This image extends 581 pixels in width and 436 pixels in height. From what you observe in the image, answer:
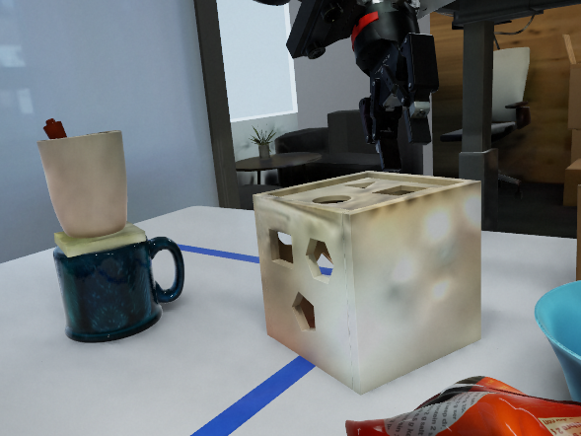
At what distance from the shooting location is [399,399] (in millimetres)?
398

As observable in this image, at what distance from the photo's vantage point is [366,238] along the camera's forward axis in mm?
385

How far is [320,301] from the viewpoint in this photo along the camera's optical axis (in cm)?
42.8

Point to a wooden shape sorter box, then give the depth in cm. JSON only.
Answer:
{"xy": [381, 319], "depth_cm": 40.5}

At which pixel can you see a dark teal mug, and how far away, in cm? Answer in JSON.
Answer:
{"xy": [98, 308], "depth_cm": 52.4}

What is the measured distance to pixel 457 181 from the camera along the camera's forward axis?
1.488 feet

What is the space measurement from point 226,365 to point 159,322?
136mm

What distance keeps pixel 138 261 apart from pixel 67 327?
103 mm

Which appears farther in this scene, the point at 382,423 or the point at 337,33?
the point at 337,33

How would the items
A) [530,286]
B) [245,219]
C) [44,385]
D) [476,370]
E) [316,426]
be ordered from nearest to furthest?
[316,426] < [476,370] < [44,385] < [530,286] < [245,219]

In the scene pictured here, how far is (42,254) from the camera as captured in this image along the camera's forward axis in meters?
0.878

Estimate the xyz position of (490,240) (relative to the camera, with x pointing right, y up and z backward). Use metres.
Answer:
(0.284, -0.032, -0.756)

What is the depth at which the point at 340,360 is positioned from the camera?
0.419 metres

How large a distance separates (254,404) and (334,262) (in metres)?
0.126

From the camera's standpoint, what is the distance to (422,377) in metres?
0.424

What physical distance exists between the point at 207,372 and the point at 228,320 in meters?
0.107

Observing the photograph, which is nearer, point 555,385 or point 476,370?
point 555,385

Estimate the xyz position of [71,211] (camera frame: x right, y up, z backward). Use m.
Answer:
(-0.216, 0.006, -0.518)

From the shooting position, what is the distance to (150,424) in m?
0.390
